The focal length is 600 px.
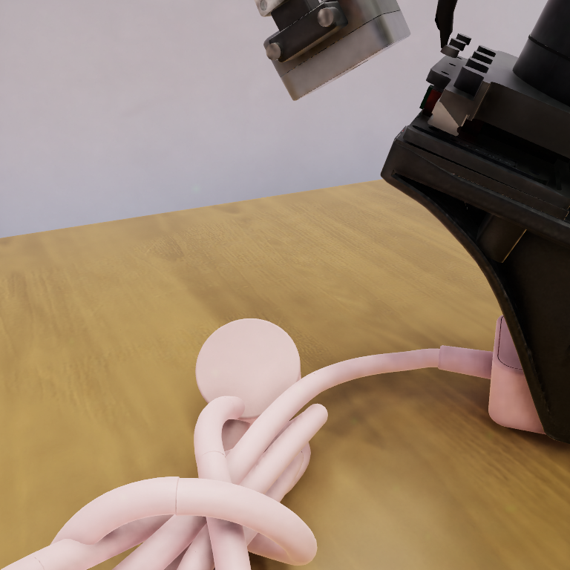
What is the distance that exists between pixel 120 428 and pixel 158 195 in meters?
0.309

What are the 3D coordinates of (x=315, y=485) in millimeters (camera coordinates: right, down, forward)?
(10, 67, 199)

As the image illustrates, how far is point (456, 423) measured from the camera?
22.7 centimetres

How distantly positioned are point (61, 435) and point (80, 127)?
30.2cm

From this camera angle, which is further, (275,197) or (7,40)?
(275,197)

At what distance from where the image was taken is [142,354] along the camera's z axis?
0.913ft

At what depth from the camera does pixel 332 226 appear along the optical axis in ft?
1.424

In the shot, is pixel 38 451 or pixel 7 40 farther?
pixel 7 40

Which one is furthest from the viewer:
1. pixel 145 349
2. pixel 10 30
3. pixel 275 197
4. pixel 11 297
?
pixel 275 197

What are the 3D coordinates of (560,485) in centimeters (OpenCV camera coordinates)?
(9.1, 6.6, 19.7)

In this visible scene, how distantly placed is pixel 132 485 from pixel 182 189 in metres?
0.412

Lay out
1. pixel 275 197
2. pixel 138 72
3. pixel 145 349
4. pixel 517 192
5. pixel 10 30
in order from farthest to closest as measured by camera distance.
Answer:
pixel 275 197
pixel 138 72
pixel 10 30
pixel 145 349
pixel 517 192

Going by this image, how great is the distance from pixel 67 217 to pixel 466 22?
1.345 ft

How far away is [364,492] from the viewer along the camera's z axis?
196mm

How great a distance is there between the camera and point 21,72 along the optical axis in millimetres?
429

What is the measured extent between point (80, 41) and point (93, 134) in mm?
68

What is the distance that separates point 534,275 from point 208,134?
371mm

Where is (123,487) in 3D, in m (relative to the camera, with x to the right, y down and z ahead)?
(-0.033, 0.042, 0.123)

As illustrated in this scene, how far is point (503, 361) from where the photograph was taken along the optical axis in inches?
8.46

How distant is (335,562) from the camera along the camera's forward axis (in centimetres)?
17.1

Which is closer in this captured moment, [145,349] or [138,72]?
[145,349]

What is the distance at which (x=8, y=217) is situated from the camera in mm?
461

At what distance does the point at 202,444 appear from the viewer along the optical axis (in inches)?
6.00
